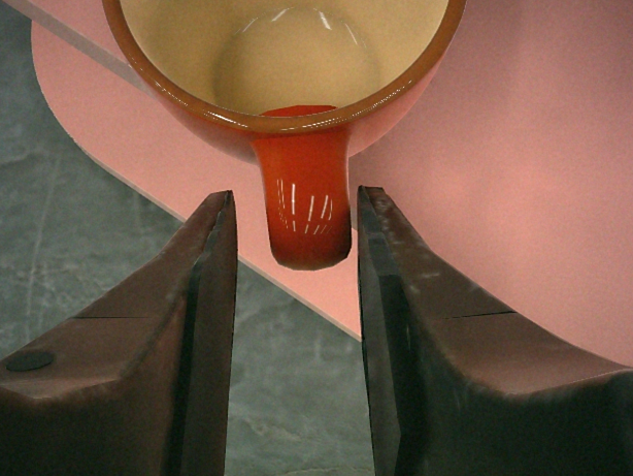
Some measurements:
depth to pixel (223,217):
0.131 metres.
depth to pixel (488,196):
0.186 metres.
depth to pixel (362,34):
0.187 metres.
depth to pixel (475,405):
0.063 metres.
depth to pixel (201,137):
0.150 metres.
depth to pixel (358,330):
0.345 metres.
